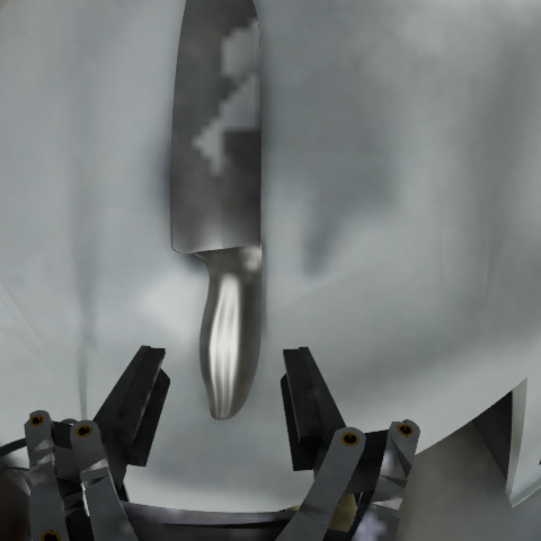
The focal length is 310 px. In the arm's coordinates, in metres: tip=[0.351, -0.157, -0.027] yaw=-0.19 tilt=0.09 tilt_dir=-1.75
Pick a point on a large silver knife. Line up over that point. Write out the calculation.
Large silver knife: pixel (207, 109)
Spot straight below the gripper: (227, 324)
Error right in the picture ≈ -0.009 m
Error up in the picture ≈ 0.119 m
Picture right, in the arm's axes = (cos(yaw), sin(yaw)) = (cos(-0.19), sin(-0.19)) = (0.982, -0.189)
Picture up, in the arm's axes = (-sin(yaw), cos(yaw)) = (0.189, 0.982)
Move = error right × picture right + error up × picture up = -0.009 × (0.982, -0.189) + 0.119 × (0.189, 0.982) = (0.014, 0.119) m
New position = tip + move = (0.351, -0.157) + (0.014, 0.119) = (0.365, -0.038) m
Distance to move = √(0.014² + 0.119²) = 0.120 m
Already lined up (within 0.02 m)? 0.120 ≥ 0.02, so no
